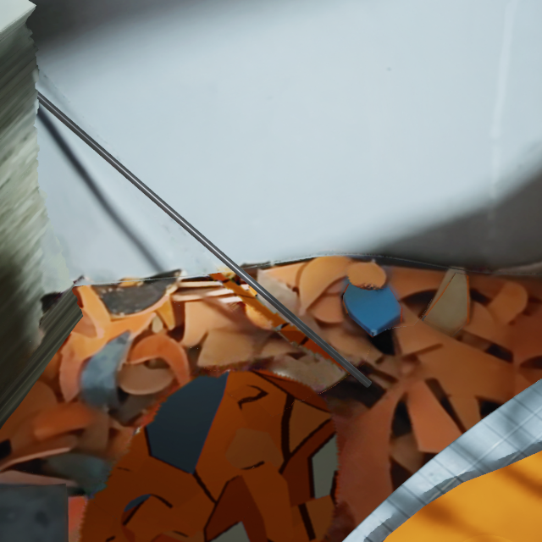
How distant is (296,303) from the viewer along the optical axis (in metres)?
1.460

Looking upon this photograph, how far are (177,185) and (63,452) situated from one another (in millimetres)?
224

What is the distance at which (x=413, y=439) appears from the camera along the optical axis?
1363mm

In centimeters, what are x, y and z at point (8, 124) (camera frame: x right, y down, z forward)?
(-17.4, -9.7, 121.6)

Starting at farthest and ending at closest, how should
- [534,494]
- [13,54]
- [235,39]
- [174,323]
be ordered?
[174,323] → [235,39] → [13,54] → [534,494]

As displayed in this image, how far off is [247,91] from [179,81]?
5.3 cm

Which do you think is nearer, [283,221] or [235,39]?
[235,39]

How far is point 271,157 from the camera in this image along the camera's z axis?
1426 millimetres

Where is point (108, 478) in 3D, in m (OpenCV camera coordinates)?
(-0.122, 0.155, 1.377)

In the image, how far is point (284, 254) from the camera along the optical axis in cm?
149.1

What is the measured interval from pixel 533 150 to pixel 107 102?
0.330m

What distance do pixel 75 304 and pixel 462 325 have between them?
0.997ft

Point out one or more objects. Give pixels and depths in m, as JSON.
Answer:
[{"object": "blue offcut", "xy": [369, 305], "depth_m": 1.437}, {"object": "thin dark rod", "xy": [93, 143], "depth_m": 1.312}, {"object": "narrow beige-grey offcut", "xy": [448, 319], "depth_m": 1.436}]

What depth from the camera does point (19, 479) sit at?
1380 millimetres

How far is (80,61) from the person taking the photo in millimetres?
1342

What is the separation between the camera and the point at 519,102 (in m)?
1.384

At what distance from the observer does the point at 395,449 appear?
53.55 inches

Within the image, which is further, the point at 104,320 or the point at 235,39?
the point at 104,320
